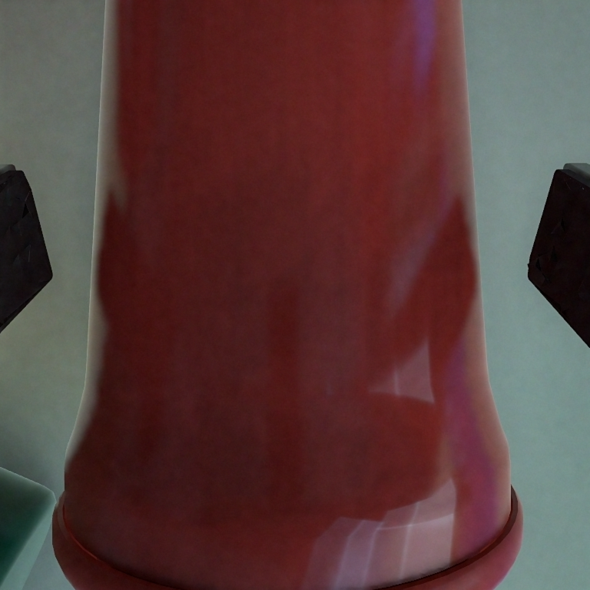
3D dist point <352, 59> to point <92, 578>	79 millimeters
3D dist point <337, 236> to point <572, 319>	45 millimeters
3D dist point <185, 371> to point <243, 102>	37 millimeters
point <92, 578> distance from viewpoint	65 millimeters
point <243, 102> distance from viewpoint	65 millimeters
viewer distance to point <337, 236>	64 millimeters
camera depth of point <572, 319>	80 millimeters
depth at point <344, 409>	63 millimeters
